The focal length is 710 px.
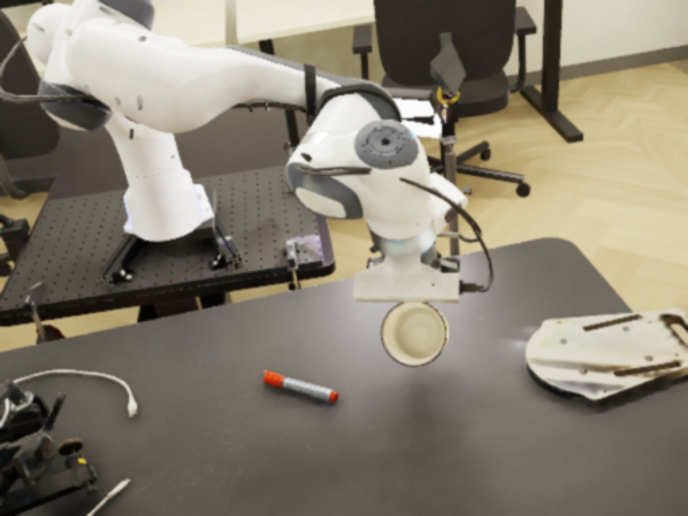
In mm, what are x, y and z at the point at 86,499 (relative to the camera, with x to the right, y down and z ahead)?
(-359, 336, 993)

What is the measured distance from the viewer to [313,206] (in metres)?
0.87

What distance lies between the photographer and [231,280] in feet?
4.63

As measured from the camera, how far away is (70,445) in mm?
1017

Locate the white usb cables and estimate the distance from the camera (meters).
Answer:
(133, 410), 1.114 meters

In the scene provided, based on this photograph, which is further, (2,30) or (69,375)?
(2,30)

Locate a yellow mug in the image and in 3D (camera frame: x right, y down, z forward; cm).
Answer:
(410, 344), at (10.3, 13.4, 110.0)

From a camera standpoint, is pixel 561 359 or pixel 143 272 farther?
pixel 143 272

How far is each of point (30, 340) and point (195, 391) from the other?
162.7 centimetres

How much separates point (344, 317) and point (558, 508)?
0.50 m

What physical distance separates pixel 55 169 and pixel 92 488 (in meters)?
1.80

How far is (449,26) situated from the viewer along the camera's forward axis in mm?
2369

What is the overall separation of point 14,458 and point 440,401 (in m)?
0.58

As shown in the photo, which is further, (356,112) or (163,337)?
(163,337)

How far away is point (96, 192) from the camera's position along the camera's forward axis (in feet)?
5.92

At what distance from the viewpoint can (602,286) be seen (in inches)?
48.51

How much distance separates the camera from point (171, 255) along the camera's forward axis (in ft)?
4.88

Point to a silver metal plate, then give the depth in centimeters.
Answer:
[567,363], 106.7 centimeters

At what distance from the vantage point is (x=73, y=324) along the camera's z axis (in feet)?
8.41

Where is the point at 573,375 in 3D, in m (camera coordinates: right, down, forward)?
(0.336, 0.173, 1.045)
